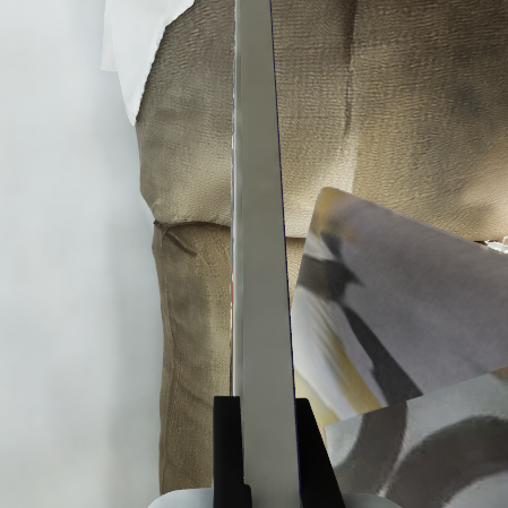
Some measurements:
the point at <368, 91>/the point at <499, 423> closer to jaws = the point at <499, 423>
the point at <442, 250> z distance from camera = 0.244 meters
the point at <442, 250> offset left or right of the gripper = right 0.110 meters
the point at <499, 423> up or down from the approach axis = down
